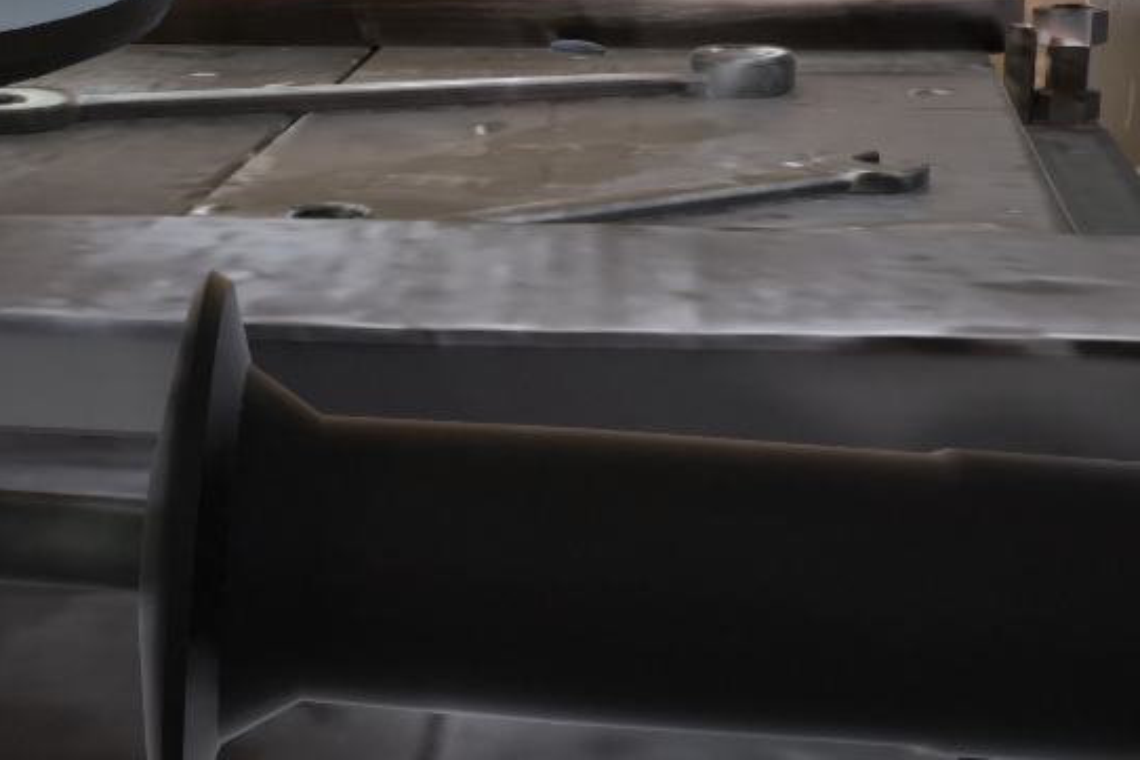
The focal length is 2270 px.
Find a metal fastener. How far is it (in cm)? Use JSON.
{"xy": [1065, 47], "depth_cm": 73.1}
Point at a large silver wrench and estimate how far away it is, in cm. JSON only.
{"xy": [751, 74], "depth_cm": 66.0}
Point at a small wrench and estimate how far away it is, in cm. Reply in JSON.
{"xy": [640, 203], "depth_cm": 51.1}
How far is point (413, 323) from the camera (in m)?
0.355
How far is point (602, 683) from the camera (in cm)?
22.7
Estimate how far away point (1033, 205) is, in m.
0.524
